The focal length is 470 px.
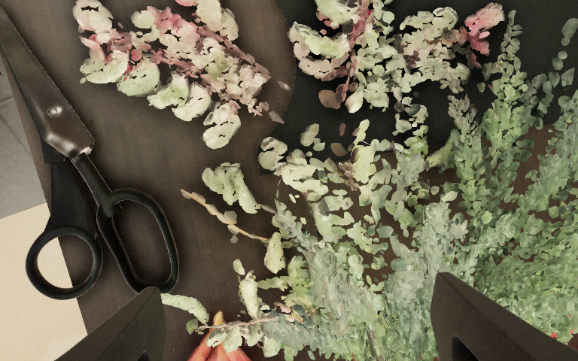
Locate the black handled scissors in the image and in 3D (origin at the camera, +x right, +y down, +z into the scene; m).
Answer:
(70, 200), at (-0.115, 0.010, 0.245)

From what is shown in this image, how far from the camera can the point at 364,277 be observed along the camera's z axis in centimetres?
29.4

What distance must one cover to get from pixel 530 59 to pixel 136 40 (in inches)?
8.96

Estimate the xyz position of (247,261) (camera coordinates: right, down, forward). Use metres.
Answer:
(-0.024, 0.048, 0.278)

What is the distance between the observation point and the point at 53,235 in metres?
0.25

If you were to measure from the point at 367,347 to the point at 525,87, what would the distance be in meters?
0.15

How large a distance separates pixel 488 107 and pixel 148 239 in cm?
21.6

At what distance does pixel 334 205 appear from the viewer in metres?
0.19

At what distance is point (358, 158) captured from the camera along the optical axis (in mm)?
211

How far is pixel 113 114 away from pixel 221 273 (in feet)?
0.35

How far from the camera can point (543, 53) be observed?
28.5 centimetres

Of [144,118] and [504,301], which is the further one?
[144,118]

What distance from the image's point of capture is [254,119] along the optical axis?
263mm

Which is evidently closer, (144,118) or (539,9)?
(144,118)

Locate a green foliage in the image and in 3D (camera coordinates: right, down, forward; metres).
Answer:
(327, 289), at (0.010, 0.028, 0.119)

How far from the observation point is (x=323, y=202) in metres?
0.17

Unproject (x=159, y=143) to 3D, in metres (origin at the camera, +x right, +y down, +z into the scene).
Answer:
(-0.070, -0.020, 0.256)

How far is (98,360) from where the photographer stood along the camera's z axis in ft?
0.26

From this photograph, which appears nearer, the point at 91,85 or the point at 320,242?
the point at 320,242
